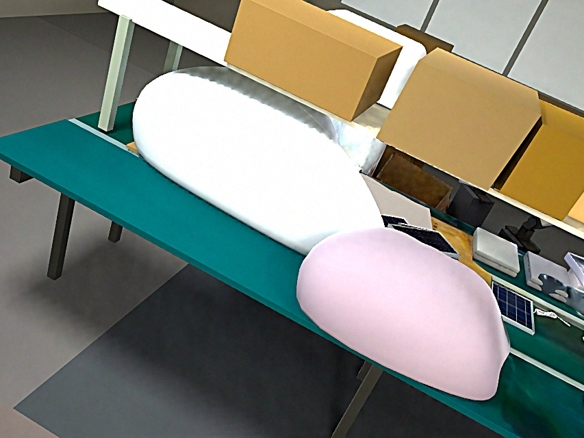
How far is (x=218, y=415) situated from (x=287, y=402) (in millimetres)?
307

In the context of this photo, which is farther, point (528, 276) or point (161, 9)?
point (528, 276)

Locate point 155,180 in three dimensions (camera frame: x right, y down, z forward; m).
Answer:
(-0.461, -0.130, 1.907)

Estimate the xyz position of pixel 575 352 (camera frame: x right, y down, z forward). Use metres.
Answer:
(0.976, 0.461, 1.918)

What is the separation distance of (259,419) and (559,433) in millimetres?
1081

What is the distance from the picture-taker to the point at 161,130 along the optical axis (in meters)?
1.883

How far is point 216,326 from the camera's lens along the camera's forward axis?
8.225 ft

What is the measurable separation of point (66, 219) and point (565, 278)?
6.683ft

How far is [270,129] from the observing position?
71.59 inches

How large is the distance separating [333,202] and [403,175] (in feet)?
4.603

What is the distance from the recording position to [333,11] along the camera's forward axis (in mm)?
2647

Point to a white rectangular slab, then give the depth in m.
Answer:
[505, 257], 2.249 m

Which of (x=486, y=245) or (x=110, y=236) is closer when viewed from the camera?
(x=486, y=245)

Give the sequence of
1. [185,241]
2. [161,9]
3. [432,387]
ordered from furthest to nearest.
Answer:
[161,9]
[185,241]
[432,387]

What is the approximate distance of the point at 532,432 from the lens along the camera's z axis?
147.4cm

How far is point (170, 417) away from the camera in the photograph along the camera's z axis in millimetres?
2029

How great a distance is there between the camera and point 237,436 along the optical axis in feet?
6.751

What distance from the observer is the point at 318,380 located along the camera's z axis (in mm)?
2441
